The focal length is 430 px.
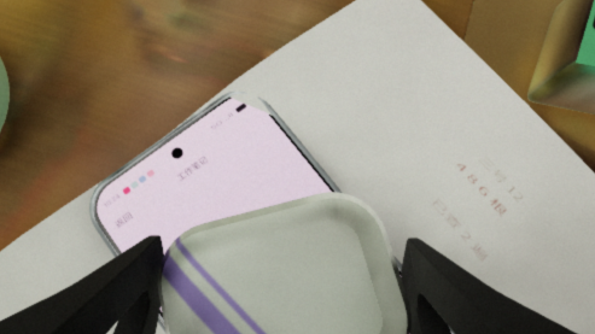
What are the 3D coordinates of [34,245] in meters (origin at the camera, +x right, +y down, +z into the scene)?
(-0.095, 0.028, 0.151)

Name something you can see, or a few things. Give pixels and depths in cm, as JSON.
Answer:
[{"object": "white earbud case", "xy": [274, 292], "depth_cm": 10.2}]

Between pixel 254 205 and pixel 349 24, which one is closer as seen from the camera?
pixel 254 205

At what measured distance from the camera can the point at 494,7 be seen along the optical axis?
1.355 feet

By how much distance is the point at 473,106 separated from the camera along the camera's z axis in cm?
16.6

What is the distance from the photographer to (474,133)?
0.537 feet

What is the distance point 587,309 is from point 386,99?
0.100 m

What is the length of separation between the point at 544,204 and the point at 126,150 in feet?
0.527

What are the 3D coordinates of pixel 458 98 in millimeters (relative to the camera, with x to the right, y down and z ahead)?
(62, -27, 166)

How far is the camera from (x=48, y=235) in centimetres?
15.2

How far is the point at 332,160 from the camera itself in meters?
0.156

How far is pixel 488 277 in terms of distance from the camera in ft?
0.498

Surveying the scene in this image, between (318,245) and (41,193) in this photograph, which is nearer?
(318,245)

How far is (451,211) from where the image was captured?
0.515ft

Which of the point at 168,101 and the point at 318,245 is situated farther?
the point at 168,101

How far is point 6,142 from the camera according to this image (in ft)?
0.553

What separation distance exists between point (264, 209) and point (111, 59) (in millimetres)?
110

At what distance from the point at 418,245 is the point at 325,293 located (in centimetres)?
2.6
